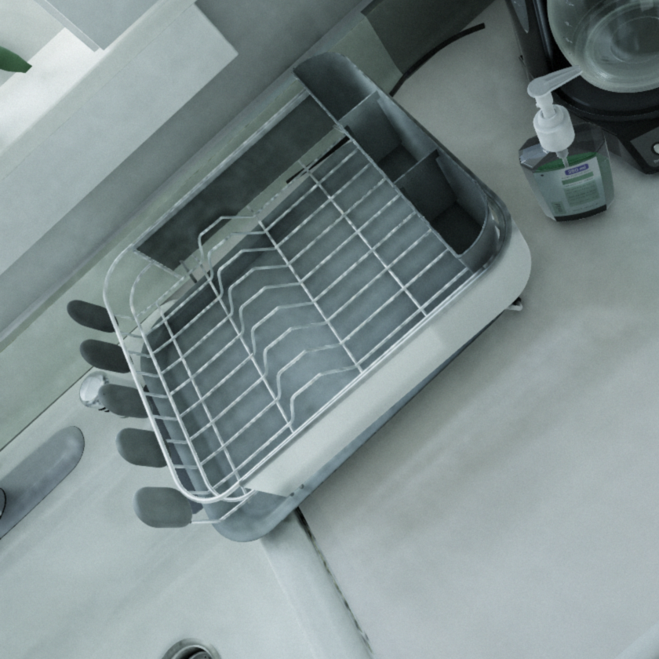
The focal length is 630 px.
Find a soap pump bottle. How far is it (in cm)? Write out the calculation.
Location: (566, 171)
Edges: (529, 185), (610, 162)
Size in pixels = sqrt((610 - 529)**2 + (185 - 162)**2) = 84 px
True size ~ 7.2 cm
Depth = focal length * true size / size in pixels = 630 * 7.2 / 84 = 54.0 cm
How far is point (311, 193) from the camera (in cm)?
73.2
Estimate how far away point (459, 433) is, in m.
0.576
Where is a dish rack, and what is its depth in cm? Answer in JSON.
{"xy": [264, 336], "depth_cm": 68.6}
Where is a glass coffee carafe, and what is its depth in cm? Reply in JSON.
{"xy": [613, 27], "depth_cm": 51.8}
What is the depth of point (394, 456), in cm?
59.2
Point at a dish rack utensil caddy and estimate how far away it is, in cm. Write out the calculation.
Location: (412, 179)
Edges: (381, 173), (425, 133)
Size in pixels = sqrt((425 - 381)**2 + (173 - 133)**2) = 59 px
True size ~ 5.1 cm
Depth = focal length * true size / size in pixels = 630 * 5.1 / 59 = 54.5 cm
